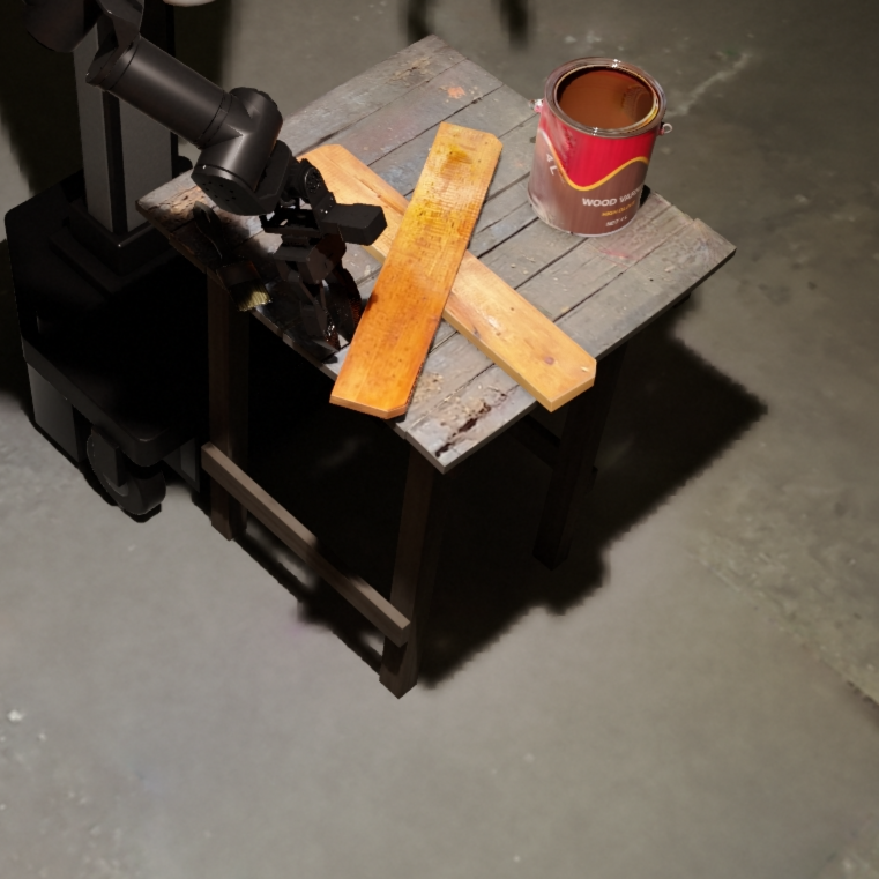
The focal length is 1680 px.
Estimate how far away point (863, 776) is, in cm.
284.0
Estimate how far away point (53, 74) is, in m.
3.829
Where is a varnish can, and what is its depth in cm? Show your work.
Position in the image: (617, 138)
Edge pixels: (598, 236), (600, 56)
Apparent size = sqrt((600 - 598)**2 + (236 - 56)**2) = 180 px
Physical size ~ 25.6 cm
Depth = focal length * physical size / apparent size = 1680 * 25.6 / 180 = 238.9 cm
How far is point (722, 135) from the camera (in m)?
3.824
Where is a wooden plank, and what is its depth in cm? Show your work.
Position in the image: (451, 187)
Edge pixels: (385, 258), (453, 284)
Apparent size = sqrt((453 - 385)**2 + (284 - 258)**2) = 73 px
Physical size ~ 10.2 cm
Depth = focal length * physical size / apparent size = 1680 * 10.2 / 73 = 234.7 cm
